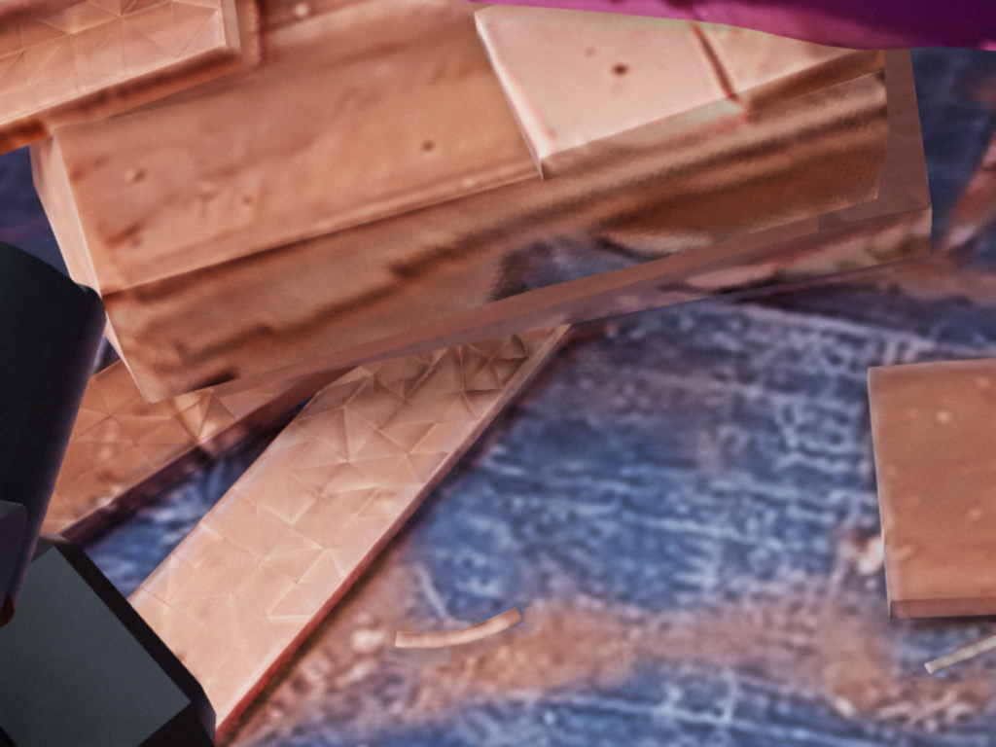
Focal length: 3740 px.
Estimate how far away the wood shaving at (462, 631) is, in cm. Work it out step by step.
Actual span ≈ 3.2 cm
Edges: (395, 645), (522, 619)
Apparent span = √((522 - 395)² + (645 - 619)²) = 130 px
Distance = focal length × actual span / apparent span = 3740 × 3.2 / 130 = 92.1 cm
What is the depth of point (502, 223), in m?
0.867
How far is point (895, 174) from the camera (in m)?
0.951
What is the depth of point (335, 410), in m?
0.951
